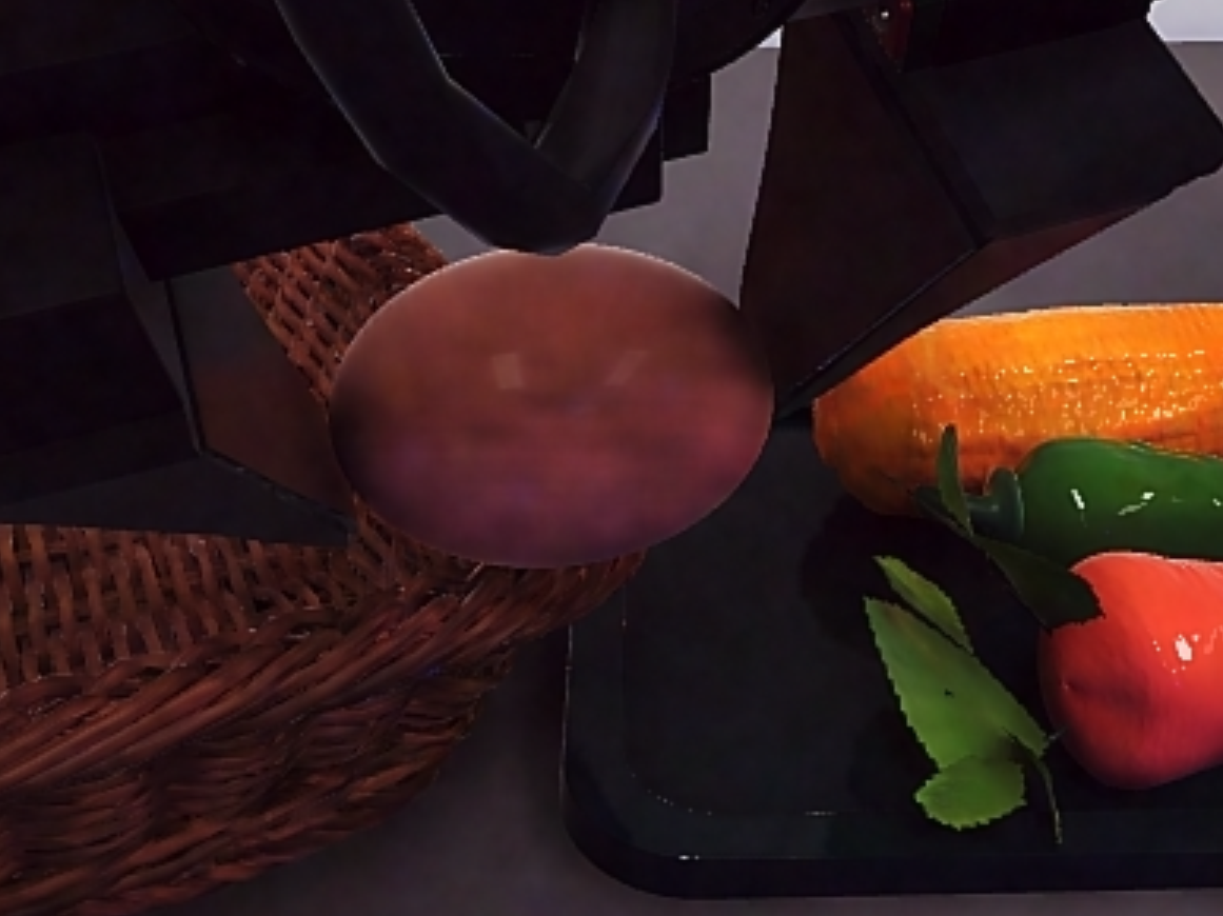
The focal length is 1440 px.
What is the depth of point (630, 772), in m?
0.26
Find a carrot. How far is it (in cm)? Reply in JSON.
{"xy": [1174, 645], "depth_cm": 24.4}
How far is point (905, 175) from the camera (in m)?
0.15
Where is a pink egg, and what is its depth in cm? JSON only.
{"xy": [614, 405], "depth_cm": 17.6}
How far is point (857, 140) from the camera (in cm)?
15.9
